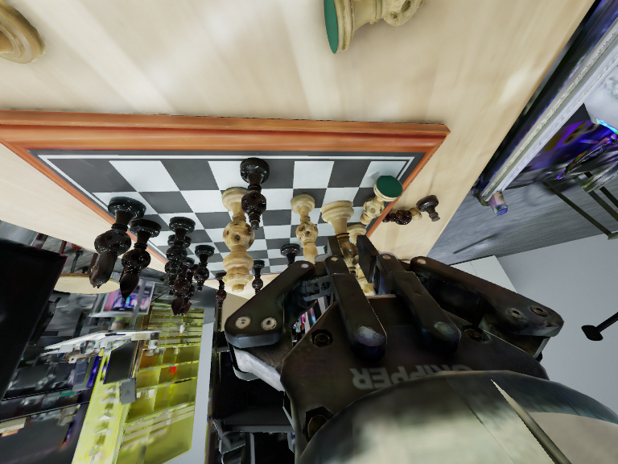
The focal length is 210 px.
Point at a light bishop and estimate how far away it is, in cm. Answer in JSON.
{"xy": [303, 207], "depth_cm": 24.4}
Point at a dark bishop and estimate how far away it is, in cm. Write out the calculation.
Location: (139, 228)
Opposite edges: (122, 297), (148, 219)
Apparent size = √((148 - 122)² + (297 - 219)²) = 82 px
Actual size ≈ 8.9 cm
Depth = focal length × actual size / apparent size = 210 × 8.9 / 82 = 22.8 cm
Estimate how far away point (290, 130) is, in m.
0.178
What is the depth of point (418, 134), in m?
0.198
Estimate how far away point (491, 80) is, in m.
0.177
